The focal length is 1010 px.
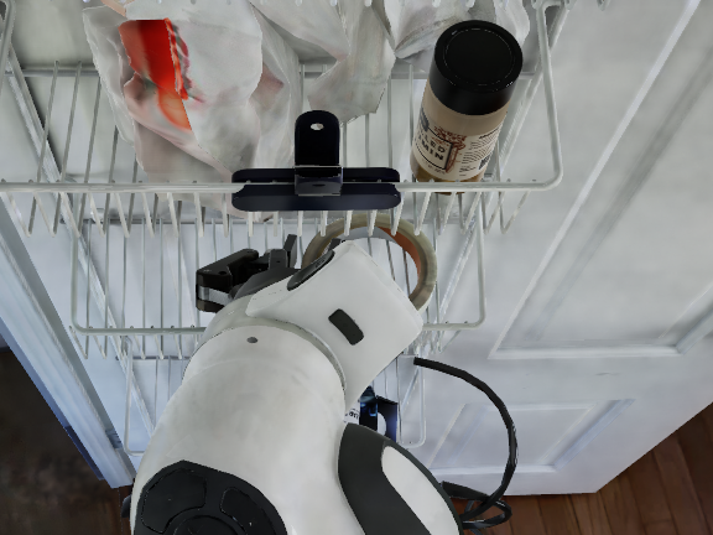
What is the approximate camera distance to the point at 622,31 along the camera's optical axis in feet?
1.954

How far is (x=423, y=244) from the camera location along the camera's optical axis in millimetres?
760

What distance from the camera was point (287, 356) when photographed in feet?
1.661

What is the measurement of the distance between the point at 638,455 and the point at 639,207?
832mm

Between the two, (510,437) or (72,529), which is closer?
(510,437)

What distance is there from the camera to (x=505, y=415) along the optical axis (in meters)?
0.603

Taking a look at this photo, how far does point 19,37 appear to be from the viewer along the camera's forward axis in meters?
0.574

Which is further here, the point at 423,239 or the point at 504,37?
the point at 423,239

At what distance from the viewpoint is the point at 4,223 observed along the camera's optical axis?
2.904 feet

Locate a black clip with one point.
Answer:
(319, 152)

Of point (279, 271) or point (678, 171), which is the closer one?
point (279, 271)

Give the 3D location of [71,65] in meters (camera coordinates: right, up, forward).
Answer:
(-0.169, 0.120, 0.599)

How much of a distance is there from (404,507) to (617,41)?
311 millimetres

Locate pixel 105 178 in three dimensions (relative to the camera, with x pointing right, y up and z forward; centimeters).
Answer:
(-17.8, 6.3, 72.1)

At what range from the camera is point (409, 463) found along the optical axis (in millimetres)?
504

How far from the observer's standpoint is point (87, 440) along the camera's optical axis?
57.88 inches

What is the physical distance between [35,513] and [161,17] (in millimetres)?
1435

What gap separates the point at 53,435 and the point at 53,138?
3.989 feet
